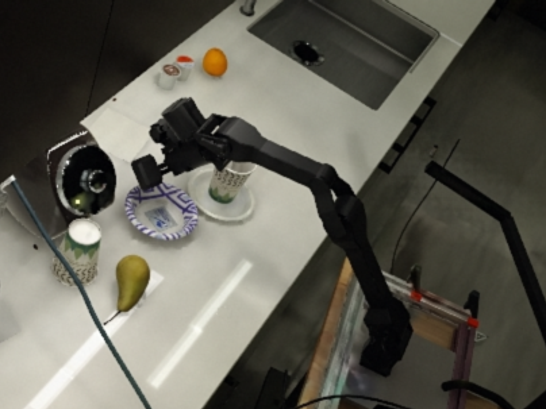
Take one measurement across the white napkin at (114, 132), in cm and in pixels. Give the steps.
Actual size: about 12.0 cm
Opposite edges: (93, 122), (141, 146)
Apparent size = sqrt((141 - 93)^2 + (146 - 122)^2) = 54 px
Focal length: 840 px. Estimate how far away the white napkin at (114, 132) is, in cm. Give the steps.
Distance = focal length * actual size / apparent size = 840 * 12.0 / 54 = 186.7 cm
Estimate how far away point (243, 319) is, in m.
1.625
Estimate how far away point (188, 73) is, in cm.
201.0
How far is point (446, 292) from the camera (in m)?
3.086
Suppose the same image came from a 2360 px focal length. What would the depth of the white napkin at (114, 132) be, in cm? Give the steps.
Distance = focal length * actual size / apparent size = 2360 * 12.0 / 54 = 524.4 cm
